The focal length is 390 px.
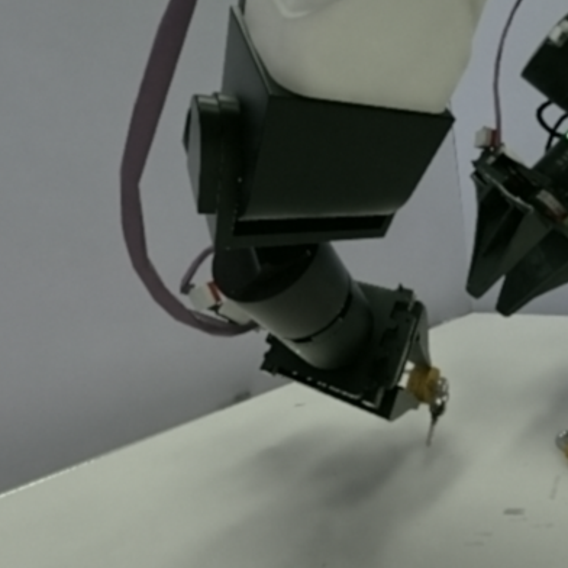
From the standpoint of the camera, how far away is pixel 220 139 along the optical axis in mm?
126

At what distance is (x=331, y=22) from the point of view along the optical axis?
86 mm

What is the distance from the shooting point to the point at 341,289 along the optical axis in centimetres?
20.4

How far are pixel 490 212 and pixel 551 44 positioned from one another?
134 mm

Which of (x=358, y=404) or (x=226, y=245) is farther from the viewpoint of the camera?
(x=358, y=404)

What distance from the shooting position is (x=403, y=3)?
0.277 feet

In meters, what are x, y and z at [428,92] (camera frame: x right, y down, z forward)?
(0.045, -0.061, 0.108)

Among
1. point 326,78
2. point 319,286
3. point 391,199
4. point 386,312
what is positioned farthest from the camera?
point 386,312

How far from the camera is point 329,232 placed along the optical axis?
168 mm

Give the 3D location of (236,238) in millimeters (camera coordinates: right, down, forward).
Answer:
(-17, -19, 157)

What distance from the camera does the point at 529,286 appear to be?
0.903 feet

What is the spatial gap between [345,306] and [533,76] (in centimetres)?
23.9

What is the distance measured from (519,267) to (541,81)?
15.1 centimetres

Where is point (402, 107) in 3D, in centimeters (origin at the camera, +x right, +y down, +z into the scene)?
(3.7, -5.6, 11.1)

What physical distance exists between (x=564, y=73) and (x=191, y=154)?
0.909 feet

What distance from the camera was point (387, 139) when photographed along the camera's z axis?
0.119 meters

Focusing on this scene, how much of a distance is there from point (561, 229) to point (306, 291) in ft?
0.647

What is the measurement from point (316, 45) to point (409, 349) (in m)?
0.213

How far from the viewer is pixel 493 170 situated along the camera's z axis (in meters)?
0.290

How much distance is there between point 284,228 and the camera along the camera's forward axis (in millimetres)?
164

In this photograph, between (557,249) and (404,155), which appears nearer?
(404,155)

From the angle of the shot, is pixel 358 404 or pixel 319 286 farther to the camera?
pixel 358 404

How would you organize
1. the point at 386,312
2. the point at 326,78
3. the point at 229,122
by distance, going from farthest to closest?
the point at 386,312 → the point at 229,122 → the point at 326,78
